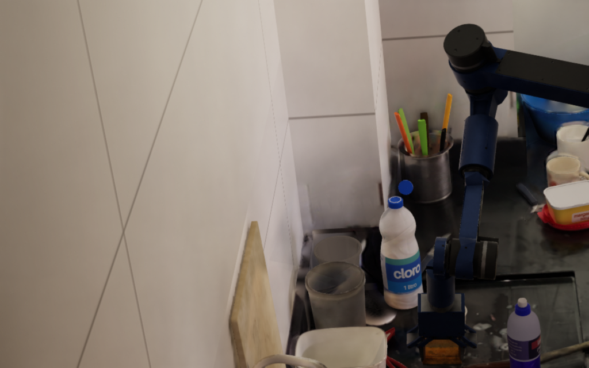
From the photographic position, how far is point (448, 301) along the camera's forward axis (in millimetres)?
2606

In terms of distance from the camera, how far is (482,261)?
2489mm

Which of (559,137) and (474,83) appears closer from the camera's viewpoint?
(474,83)

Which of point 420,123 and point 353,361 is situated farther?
point 420,123

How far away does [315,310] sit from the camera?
3000 mm

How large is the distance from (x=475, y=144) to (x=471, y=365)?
1.715 ft

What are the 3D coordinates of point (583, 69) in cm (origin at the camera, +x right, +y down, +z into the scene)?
(48.0, -18.9, 253.3)

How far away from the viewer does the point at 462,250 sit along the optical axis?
2495mm

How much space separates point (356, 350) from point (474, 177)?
20.73 inches

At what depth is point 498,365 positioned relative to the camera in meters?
2.91

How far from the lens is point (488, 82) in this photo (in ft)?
8.66

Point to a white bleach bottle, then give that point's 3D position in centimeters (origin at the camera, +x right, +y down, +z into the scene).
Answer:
(396, 270), at (20.7, 17.5, 309.2)

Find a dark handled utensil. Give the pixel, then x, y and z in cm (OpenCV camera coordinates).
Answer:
(534,204), at (53.3, 4.7, 339.8)

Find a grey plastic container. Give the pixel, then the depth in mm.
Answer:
(330, 283), 3066 mm

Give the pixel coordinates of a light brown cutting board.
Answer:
(256, 302)

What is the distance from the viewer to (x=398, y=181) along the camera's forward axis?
3.45 meters

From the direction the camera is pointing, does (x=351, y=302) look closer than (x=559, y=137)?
Yes

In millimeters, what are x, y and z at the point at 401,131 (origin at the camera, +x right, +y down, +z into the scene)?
(237, -116, 3392)

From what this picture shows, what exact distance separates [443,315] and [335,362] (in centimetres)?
38.2

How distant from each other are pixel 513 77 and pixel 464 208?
0.782 feet

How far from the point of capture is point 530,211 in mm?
3378

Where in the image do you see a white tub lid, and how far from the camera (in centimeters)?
(558, 196), 330.9 centimeters
